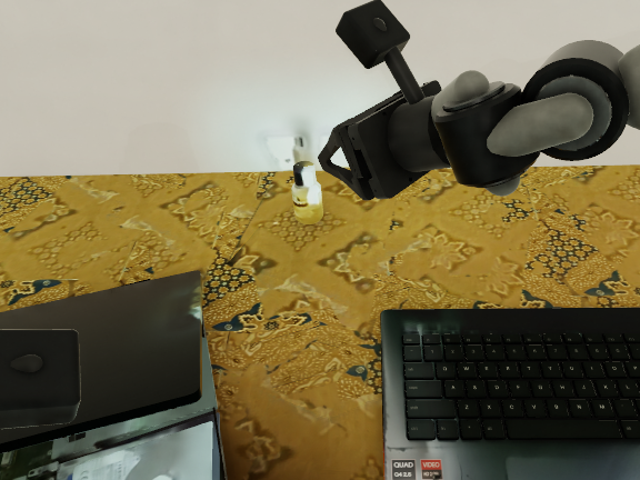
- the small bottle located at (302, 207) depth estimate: 0.63 metres
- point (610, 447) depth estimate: 0.42 metres
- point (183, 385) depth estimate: 0.37 metres
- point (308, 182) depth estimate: 0.62 metres
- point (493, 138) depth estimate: 0.34 metres
